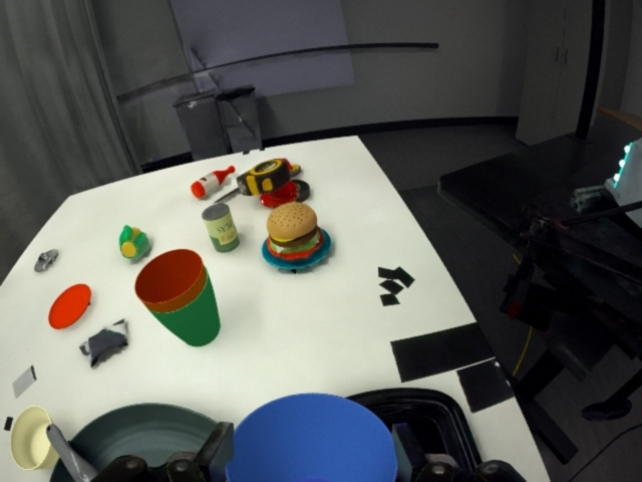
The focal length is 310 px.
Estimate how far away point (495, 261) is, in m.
1.411
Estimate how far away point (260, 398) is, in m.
0.271
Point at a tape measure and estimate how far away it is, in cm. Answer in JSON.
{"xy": [249, 185], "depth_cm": 50.9}
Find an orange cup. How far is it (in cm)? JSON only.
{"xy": [175, 269], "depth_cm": 32.1}
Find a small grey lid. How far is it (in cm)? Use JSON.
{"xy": [42, 261], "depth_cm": 46.2}
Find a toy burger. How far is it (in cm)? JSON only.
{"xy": [284, 228], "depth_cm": 38.1}
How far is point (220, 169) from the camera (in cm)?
69.7
